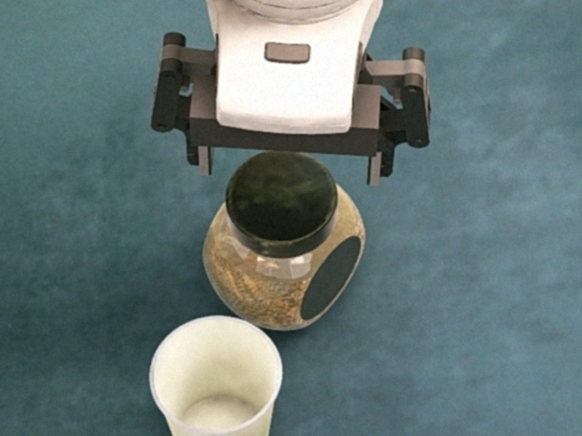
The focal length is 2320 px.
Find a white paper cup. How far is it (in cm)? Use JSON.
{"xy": [235, 395], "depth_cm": 136.4}
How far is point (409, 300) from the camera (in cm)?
141.0
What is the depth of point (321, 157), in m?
1.465
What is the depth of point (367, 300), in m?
1.410
